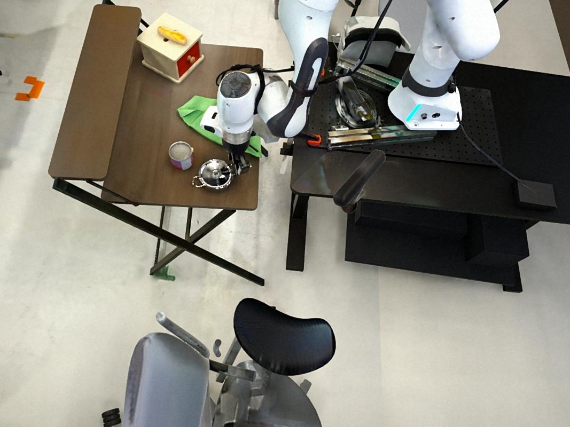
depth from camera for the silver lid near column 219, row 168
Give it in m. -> 1.28 m
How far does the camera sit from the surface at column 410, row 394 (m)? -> 1.78 m
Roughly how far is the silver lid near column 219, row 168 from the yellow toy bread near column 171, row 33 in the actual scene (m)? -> 0.46 m
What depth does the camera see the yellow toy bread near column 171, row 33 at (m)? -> 1.35 m
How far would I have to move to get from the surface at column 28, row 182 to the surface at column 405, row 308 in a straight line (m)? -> 1.80 m
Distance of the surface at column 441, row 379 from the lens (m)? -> 1.82 m
